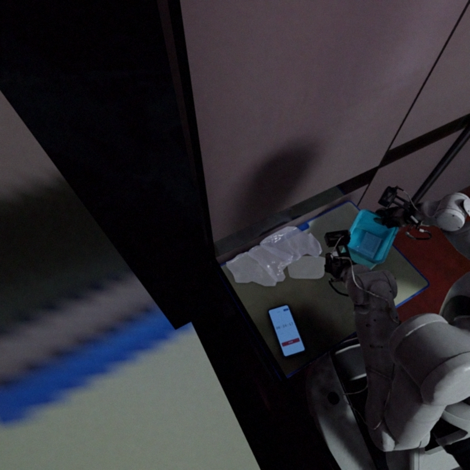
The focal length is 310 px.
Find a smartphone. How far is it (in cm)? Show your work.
Pixel: (277, 320)
Edges: (277, 306), (295, 355)
Span in pixels = sqrt((295 - 277)^2 + (355 - 306)^2) = 52 px
Real span: about 16.6 cm
Depth = focal length * real span / span in pixels = 310 * 16.6 / 52 = 99.0 cm
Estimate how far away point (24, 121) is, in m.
0.552
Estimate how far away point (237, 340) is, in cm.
177.7
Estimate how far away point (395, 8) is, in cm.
65.0
